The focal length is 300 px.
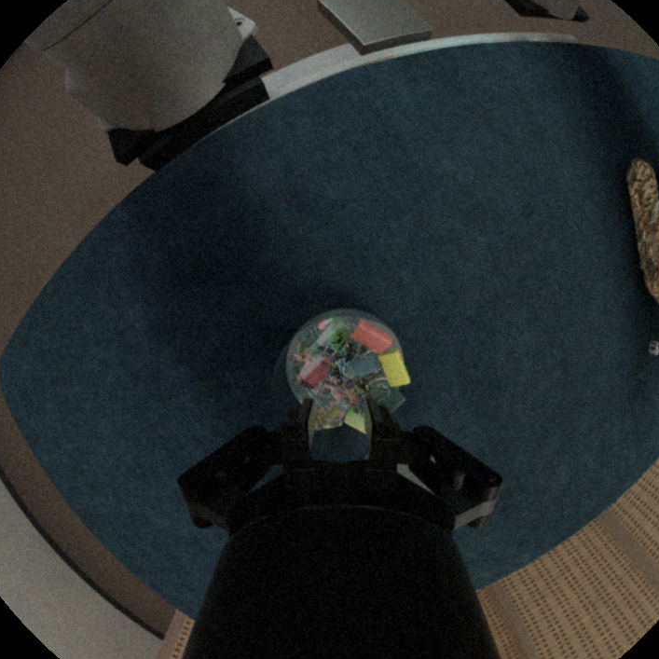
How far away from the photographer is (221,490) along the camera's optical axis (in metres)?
0.10

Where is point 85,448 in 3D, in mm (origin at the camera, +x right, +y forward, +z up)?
(-325, 276, -156)

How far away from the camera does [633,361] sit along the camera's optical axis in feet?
0.76

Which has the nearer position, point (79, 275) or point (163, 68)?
point (163, 68)

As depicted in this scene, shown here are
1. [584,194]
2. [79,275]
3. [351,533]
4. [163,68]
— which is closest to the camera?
[351,533]

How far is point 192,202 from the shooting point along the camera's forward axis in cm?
22.1

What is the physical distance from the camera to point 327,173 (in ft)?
0.70

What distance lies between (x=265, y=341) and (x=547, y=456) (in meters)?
0.33

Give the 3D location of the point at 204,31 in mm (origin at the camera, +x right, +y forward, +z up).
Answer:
(-100, 131, 231)

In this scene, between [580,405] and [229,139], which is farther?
[580,405]

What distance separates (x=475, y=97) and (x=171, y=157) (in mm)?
306

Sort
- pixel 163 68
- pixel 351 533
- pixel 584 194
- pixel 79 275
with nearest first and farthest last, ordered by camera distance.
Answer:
pixel 351 533 < pixel 163 68 < pixel 584 194 < pixel 79 275

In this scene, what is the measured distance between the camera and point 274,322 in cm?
23.7

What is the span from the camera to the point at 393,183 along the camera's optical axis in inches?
8.43

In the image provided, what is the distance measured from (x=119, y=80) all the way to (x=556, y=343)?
44.1 cm

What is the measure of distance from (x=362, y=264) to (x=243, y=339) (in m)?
0.12

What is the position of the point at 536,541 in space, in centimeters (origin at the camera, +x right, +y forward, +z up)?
(30.7, 28.4, -31.7)

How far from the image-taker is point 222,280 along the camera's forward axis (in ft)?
0.76

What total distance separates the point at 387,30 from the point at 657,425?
2.275 ft

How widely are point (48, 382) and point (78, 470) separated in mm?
135

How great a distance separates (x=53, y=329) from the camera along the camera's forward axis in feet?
0.81

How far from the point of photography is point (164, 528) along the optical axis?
0.29 m
